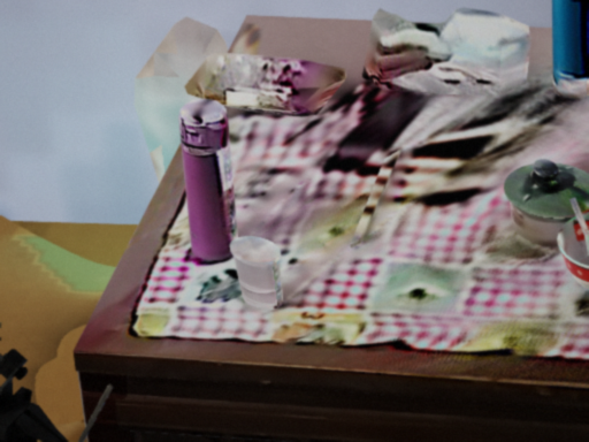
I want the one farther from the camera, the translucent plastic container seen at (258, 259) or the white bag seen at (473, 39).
Looks like the white bag.

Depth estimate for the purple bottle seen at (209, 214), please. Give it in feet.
Somewhere near 10.7 feet.

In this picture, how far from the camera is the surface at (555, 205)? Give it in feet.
That's 10.6 feet.

